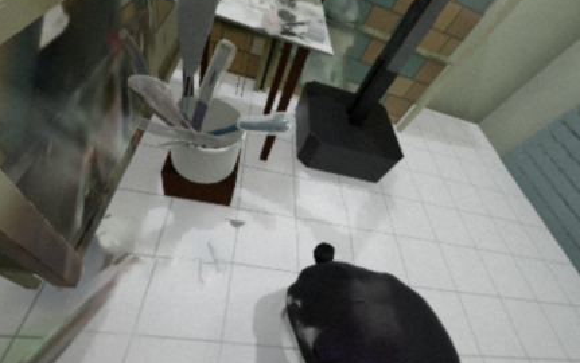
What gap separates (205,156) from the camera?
89.5 centimetres

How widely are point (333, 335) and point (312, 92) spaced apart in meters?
1.361

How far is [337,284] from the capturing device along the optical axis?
35.14 inches

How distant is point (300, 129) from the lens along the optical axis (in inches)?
61.55

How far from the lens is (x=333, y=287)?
0.885 m

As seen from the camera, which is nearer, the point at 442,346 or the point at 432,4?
the point at 442,346

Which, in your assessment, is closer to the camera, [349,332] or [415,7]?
[349,332]

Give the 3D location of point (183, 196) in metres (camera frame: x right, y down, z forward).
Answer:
(-0.502, 0.073, 1.137)

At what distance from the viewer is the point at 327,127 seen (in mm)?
1455

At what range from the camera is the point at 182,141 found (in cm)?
79.4

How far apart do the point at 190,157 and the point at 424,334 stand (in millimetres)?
989

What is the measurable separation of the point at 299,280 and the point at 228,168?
0.535m

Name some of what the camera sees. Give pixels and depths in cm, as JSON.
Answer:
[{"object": "black backpack", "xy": [359, 338], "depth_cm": 76.7}]

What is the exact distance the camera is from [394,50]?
1.251m

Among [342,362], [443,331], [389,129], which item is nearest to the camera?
[342,362]

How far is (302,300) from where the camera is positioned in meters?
0.860

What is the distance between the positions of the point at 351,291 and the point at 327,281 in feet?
0.290

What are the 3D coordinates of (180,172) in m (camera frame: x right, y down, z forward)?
(-0.452, -0.035, 1.004)
